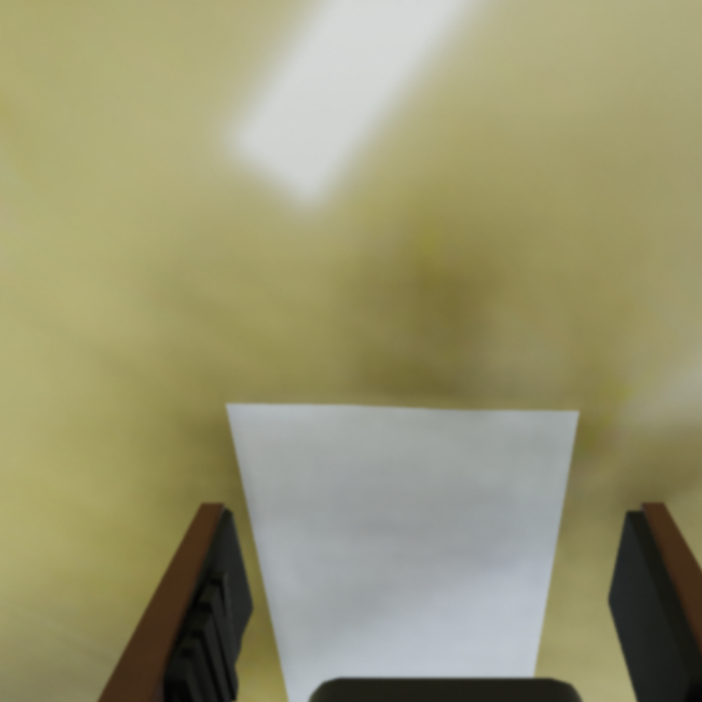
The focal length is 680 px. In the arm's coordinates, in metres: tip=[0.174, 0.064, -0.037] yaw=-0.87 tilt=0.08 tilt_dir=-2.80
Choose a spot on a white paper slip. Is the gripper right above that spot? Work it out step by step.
White paper slip: pixel (405, 534)
Where the gripper would land: (433, 489)
Offset right in the image ≈ -0.006 m
Offset up in the image ≈ -0.015 m
Image right, in the arm's axes = (cos(yaw), sin(yaw)) = (cos(-0.87), sin(-0.87)) = (0.645, -0.764)
Image up, in the arm's axes = (-sin(yaw), cos(yaw)) = (0.764, 0.645)
Move = offset right × image right + offset up × image up = -0.006 × (0.645, -0.764) + (-0.015) × (0.764, 0.645) = (-0.015, -0.005) m
Target = tip + move = (0.174, 0.064) + (-0.015, -0.005) = (0.159, 0.059) m
Length of the move = √((-0.015)² + (-0.005)²) = 0.016 m
Lined up (within 0.02 m)? 0.016 < 0.02, so yes
